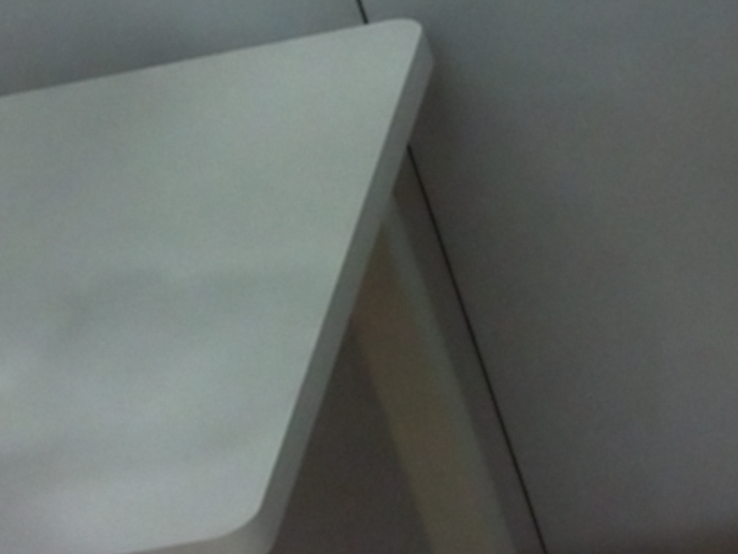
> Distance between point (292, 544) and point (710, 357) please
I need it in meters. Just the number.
0.32
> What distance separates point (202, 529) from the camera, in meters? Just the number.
3.66
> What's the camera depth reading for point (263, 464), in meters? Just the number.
3.70
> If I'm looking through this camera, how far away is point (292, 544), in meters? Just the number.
4.37
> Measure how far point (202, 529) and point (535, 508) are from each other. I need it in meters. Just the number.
0.69
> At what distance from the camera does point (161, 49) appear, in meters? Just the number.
4.20
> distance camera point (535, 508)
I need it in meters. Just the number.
4.32
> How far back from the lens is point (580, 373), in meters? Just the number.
4.26
